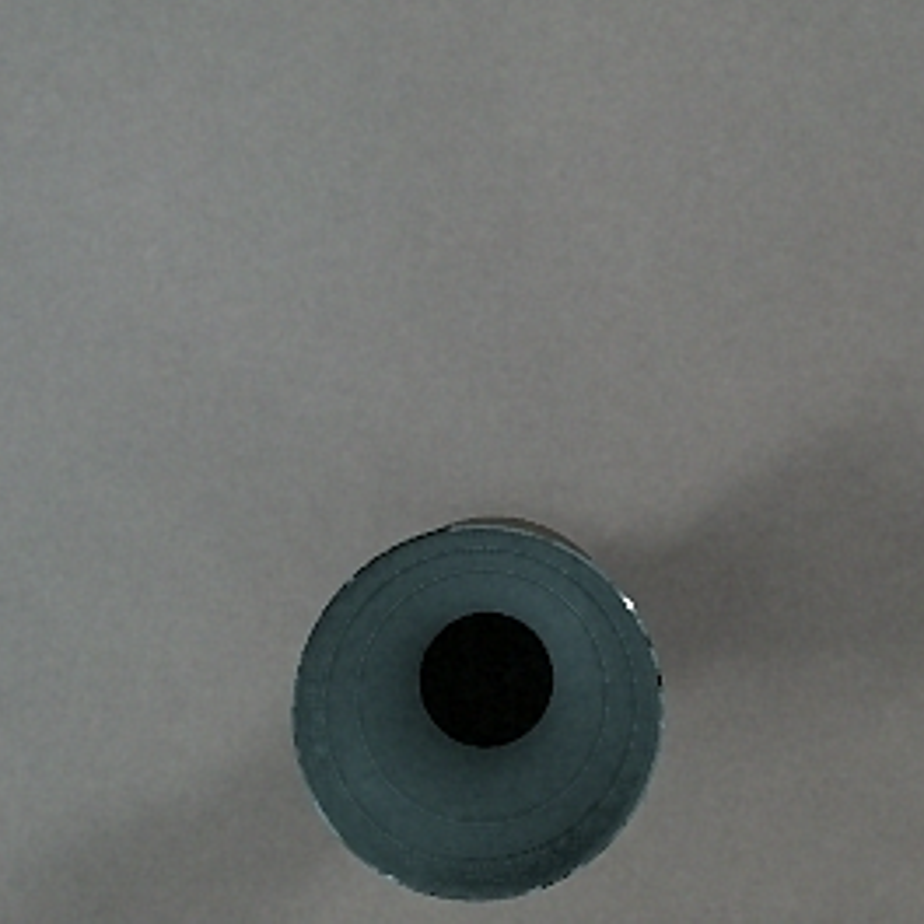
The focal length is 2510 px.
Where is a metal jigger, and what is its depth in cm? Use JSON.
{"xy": [470, 782], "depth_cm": 35.1}
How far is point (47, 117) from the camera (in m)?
0.434
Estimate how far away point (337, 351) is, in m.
0.434
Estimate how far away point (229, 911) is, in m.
0.427
